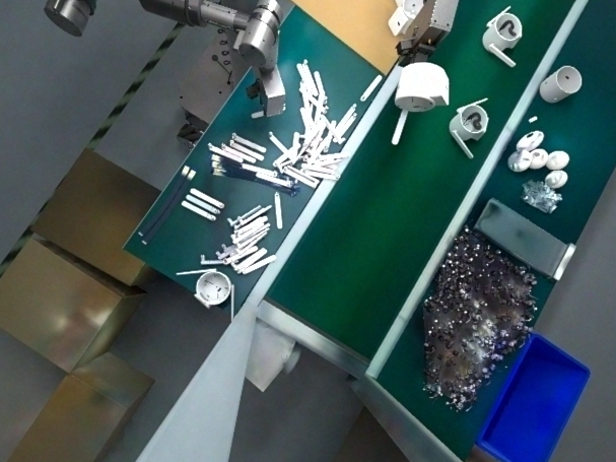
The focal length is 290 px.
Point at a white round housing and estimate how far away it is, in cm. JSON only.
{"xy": [411, 96], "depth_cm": 58.4}
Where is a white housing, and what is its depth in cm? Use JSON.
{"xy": [567, 76], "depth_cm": 93.7}
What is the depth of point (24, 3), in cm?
151.5
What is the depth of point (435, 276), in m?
0.893
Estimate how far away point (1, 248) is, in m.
1.439
